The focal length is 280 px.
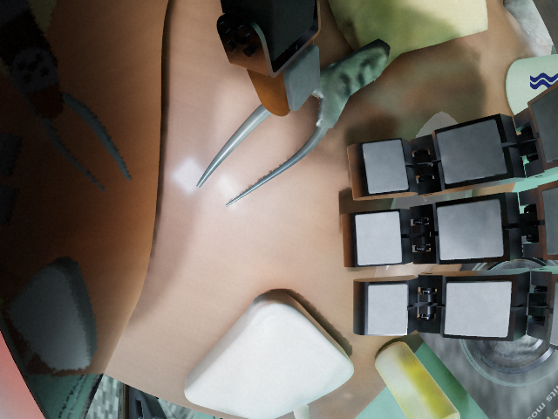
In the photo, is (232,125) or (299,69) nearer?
(299,69)

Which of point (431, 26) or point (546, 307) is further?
point (431, 26)

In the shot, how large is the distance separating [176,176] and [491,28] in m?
0.277

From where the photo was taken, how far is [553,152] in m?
0.071

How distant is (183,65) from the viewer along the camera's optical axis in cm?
14.6

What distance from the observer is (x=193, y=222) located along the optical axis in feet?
0.568

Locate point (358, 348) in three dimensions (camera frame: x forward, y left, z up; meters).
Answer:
(0.221, -0.070, -0.123)

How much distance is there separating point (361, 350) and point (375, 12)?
264mm

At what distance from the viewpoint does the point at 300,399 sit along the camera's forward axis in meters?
0.190

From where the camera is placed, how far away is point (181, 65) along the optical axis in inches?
5.75

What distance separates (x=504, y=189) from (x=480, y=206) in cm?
14.4

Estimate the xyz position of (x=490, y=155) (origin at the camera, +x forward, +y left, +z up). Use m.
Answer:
(0.102, -0.097, 0.025)

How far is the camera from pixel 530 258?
143 mm

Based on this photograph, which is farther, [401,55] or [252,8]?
[401,55]

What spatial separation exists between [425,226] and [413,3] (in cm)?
14.5

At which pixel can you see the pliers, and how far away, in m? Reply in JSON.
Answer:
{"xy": [371, 65], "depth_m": 0.150}

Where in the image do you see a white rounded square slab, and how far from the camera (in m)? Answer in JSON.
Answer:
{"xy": [281, 353], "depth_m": 0.176}

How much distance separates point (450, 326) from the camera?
0.355ft

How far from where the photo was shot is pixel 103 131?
75 millimetres
